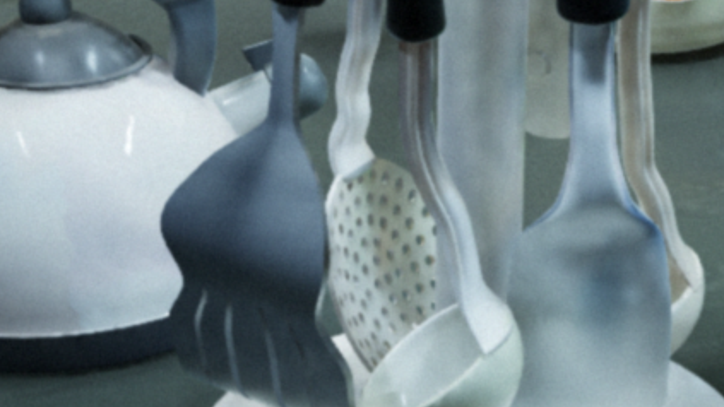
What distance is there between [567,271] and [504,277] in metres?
0.022

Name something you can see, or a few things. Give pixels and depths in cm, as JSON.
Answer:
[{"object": "white kettle", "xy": [40, 207], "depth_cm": 47.0}, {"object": "toy slotted turner", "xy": [223, 212], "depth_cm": 37.7}, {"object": "kettle lid", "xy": [103, 57], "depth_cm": 49.6}, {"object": "kitchen utensil", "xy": [471, 394], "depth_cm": 35.9}]

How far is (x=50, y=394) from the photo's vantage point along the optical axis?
472mm

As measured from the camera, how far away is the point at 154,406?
0.466 meters

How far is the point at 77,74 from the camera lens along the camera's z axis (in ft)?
1.607

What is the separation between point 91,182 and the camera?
1.555 ft

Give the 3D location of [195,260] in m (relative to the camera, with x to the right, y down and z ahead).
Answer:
(-0.037, 0.013, 0.385)

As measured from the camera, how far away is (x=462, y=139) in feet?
1.255

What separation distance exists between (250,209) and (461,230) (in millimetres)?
47

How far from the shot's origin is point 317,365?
379 millimetres

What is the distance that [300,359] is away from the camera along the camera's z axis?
381 millimetres

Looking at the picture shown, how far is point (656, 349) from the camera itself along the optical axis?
390mm

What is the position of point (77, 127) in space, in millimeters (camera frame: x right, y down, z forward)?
(-78, -21, 479)
